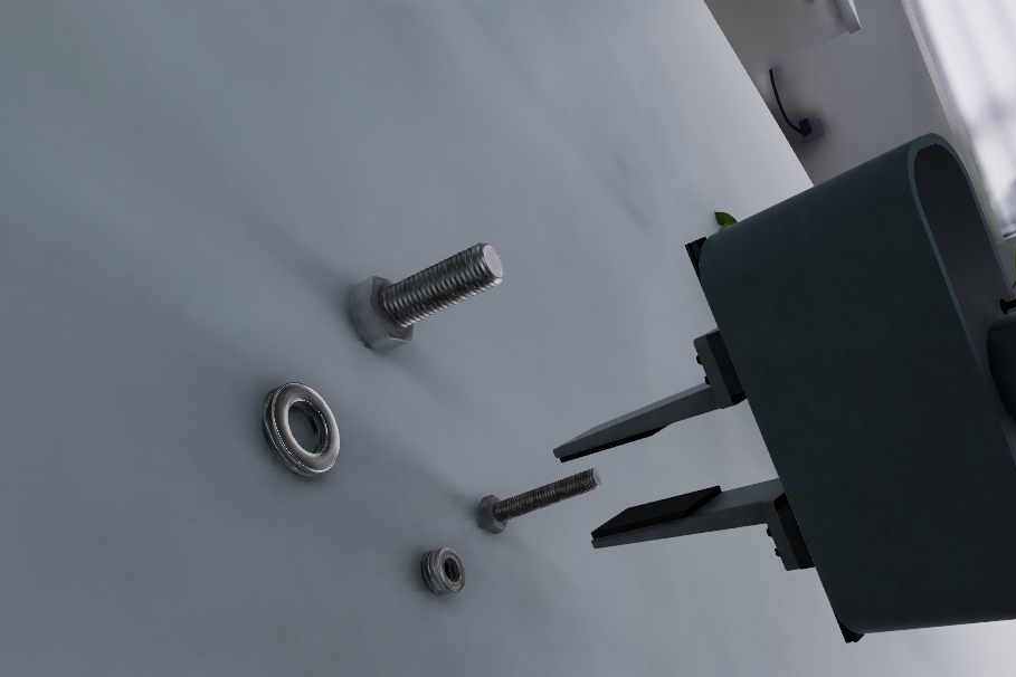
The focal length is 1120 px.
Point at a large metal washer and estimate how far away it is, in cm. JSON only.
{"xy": [291, 391], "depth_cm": 42.0}
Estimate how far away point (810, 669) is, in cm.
87.9
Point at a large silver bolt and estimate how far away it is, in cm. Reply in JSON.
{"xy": [385, 305], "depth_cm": 48.2}
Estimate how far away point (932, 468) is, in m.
0.355
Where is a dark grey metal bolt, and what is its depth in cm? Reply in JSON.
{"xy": [490, 515], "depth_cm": 51.7}
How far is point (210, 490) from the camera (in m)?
0.376
